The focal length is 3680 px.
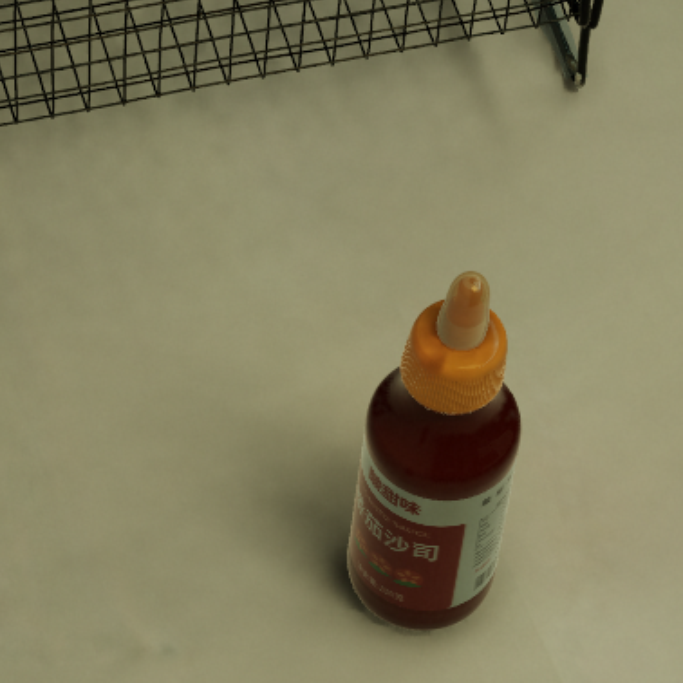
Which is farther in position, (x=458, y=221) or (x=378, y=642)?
(x=458, y=221)

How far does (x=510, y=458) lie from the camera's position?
1.17 m

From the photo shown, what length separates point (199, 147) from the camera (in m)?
1.34

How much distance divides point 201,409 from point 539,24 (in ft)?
0.62

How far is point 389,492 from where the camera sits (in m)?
1.17

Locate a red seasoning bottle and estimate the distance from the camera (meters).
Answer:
(432,499), 1.165 meters

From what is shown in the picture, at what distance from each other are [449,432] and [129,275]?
0.20 meters

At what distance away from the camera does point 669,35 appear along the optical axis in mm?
1389

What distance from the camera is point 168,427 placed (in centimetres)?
127.6

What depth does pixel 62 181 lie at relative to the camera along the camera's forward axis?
52.47 inches

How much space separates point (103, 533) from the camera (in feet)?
4.10

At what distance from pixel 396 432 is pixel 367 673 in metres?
0.11

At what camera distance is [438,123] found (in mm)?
1358

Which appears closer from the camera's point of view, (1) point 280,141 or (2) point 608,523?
(2) point 608,523

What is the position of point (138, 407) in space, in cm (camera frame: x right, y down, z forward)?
(-7.1, 2.3, 128.0)

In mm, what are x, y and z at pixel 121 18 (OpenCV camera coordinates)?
(-82, -120, 1377)

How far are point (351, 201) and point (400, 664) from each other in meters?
0.19

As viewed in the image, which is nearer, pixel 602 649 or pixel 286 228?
pixel 602 649
